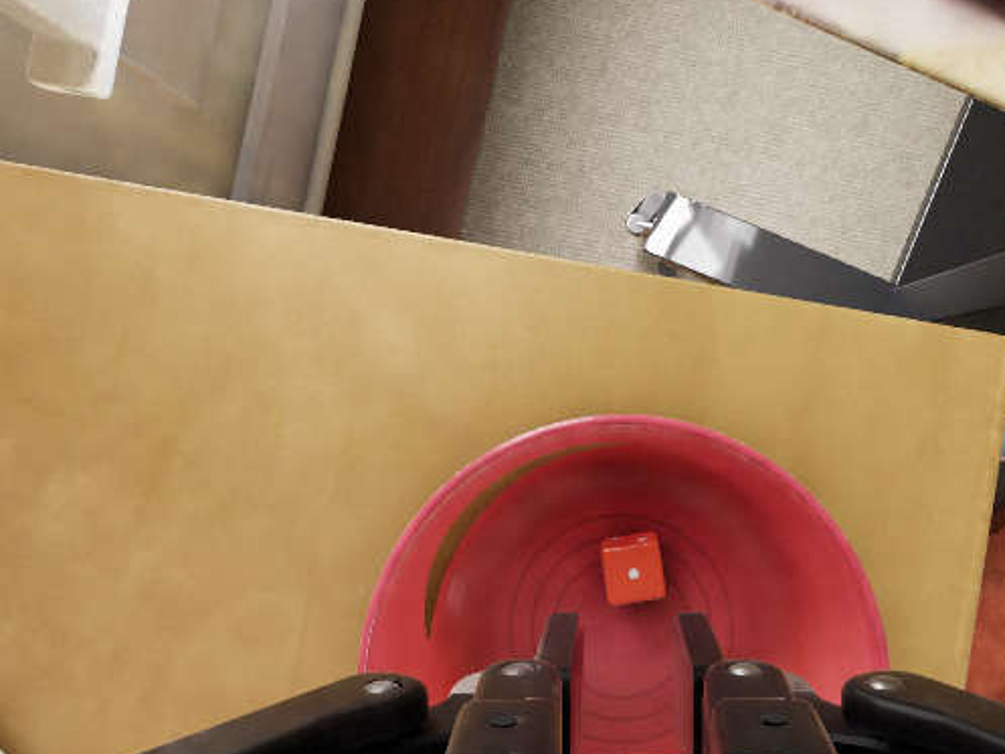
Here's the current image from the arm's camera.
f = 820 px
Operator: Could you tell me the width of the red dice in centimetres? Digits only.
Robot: 1.5
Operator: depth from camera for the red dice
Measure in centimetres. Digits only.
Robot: 21.3
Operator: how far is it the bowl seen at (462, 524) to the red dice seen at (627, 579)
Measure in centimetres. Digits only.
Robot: 4.6
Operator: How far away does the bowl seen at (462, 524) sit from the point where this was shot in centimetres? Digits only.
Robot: 21.6
